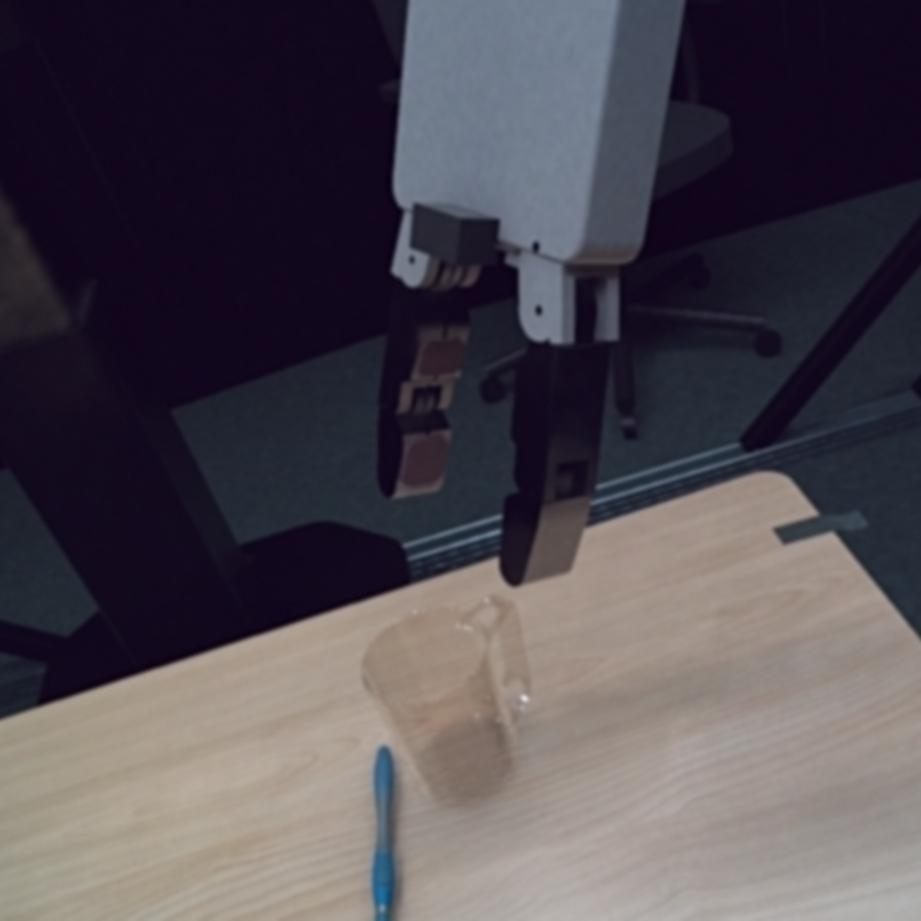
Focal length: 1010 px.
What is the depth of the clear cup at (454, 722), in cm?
61.0
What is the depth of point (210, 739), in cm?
71.1
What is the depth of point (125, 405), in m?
1.03
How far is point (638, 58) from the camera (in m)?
0.42
